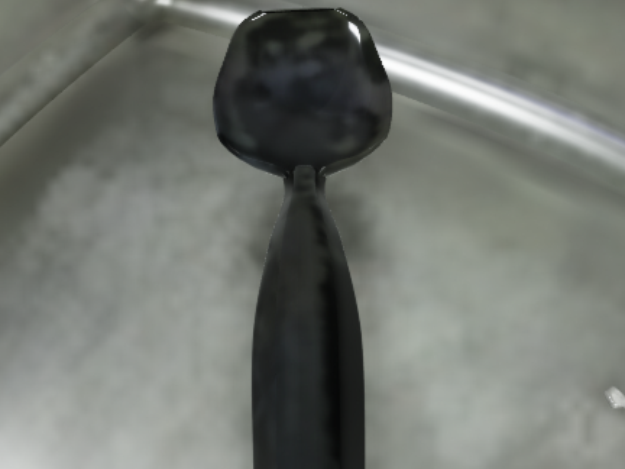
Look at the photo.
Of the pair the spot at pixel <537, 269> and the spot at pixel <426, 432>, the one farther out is the spot at pixel <537, 269>.
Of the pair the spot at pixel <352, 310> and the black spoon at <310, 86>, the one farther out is the black spoon at <310, 86>.
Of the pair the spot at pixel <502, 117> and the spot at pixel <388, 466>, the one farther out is the spot at pixel <502, 117>.
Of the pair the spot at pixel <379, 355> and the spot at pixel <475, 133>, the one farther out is the spot at pixel <475, 133>.
